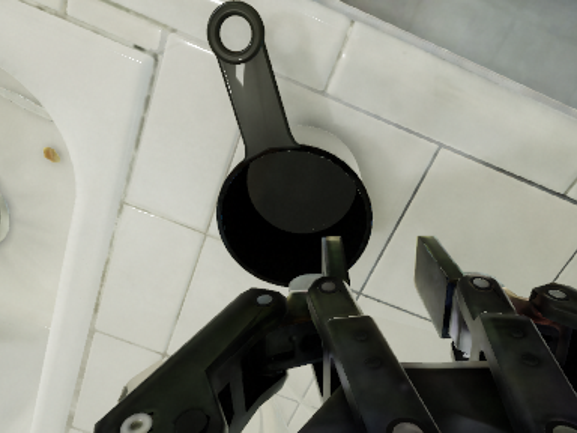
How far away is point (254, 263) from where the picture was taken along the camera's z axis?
0.229 meters

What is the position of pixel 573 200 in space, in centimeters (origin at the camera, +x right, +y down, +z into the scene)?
(17.2, -1.0, 25.5)

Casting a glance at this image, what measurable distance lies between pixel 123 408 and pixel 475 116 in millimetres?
226

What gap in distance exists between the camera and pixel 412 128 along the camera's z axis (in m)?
0.247

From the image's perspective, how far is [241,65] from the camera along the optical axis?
18.6 centimetres

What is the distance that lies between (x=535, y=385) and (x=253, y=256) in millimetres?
169

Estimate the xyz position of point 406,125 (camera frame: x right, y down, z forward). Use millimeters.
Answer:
(68, -52, 246)

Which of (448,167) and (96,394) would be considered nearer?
(448,167)

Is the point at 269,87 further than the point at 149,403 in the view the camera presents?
Yes

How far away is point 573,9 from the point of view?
99.3 centimetres

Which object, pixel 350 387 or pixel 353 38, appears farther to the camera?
pixel 353 38

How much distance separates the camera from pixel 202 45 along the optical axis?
241 millimetres

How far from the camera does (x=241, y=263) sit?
0.223m

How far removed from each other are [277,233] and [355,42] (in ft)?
0.388

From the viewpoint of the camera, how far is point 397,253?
0.280m

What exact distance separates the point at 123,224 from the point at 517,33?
3.565ft

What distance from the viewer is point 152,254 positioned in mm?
298
